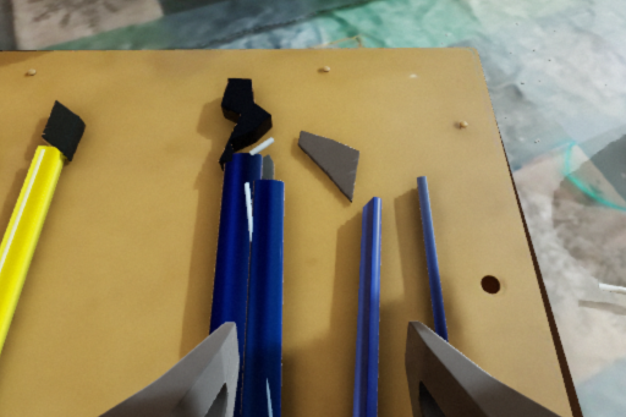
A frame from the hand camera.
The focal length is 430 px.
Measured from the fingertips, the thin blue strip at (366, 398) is 51 millimetres away.
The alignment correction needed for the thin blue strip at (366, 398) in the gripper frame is 16 millimetres right and 44 millimetres down.
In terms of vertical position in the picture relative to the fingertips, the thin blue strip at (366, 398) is further down.
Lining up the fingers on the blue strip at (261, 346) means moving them 22 millimetres left and 33 millimetres down.
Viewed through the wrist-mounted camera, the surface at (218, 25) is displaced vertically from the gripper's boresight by 74 millimetres up.
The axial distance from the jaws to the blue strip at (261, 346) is 35 millimetres.
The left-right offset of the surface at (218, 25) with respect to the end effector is 67 millimetres left.
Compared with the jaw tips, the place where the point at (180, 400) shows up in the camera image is lower.
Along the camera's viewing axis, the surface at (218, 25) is 291 millimetres out.
